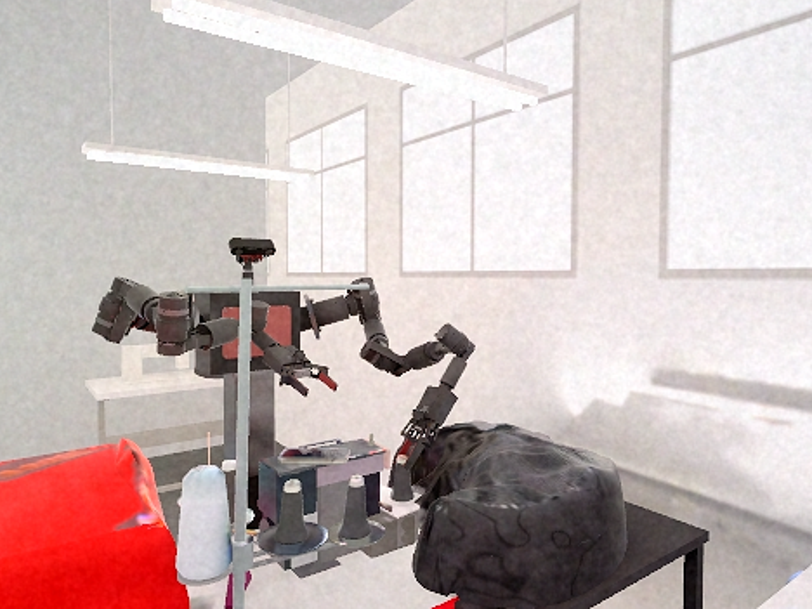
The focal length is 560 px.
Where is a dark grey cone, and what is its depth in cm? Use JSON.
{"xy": [358, 526], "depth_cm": 110.9}
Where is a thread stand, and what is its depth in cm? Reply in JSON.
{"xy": [311, 542], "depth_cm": 105.5}
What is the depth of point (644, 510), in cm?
165.3
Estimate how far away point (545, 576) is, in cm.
117.9
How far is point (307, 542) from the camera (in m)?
1.05
